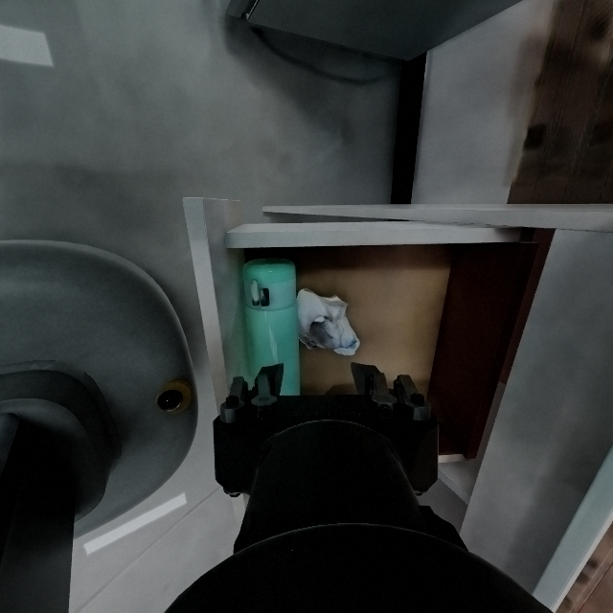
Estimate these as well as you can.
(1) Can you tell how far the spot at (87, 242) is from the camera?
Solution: 576 millimetres.
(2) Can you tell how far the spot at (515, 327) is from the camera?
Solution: 512 millimetres.
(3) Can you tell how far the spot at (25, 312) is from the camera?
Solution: 360 millimetres.
